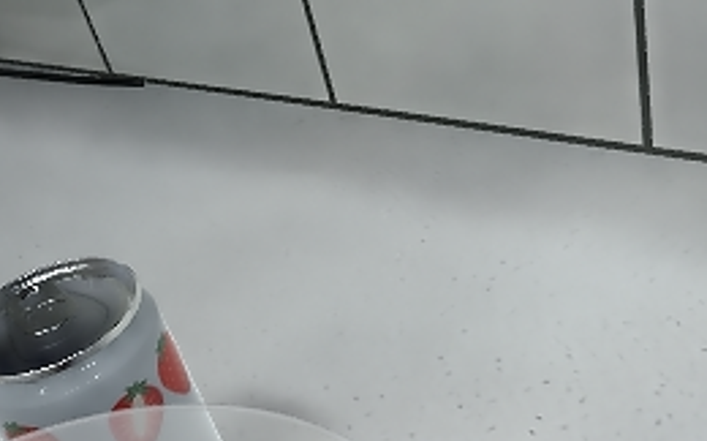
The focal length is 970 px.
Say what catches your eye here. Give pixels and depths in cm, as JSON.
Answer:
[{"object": "soda can", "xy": [74, 325], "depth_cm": 28.4}]

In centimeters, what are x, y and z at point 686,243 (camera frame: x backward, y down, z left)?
(-41.1, 1.0, -14.6)

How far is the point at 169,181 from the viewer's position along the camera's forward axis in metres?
0.57

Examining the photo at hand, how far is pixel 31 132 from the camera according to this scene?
26.48 inches

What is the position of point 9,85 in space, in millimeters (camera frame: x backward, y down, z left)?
(-752, -97, 250)

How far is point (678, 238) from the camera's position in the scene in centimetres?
41.6

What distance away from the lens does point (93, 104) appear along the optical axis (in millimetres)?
687

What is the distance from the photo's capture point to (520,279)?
1.374 feet

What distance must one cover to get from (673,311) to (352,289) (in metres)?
0.14

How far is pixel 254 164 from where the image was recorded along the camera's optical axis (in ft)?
1.85

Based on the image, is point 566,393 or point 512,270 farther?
point 512,270

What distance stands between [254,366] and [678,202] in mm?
206

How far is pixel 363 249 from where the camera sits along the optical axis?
0.47 meters

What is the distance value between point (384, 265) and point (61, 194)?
23.1 cm

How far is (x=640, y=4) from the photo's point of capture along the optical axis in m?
0.43

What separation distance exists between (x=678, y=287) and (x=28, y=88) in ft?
1.71
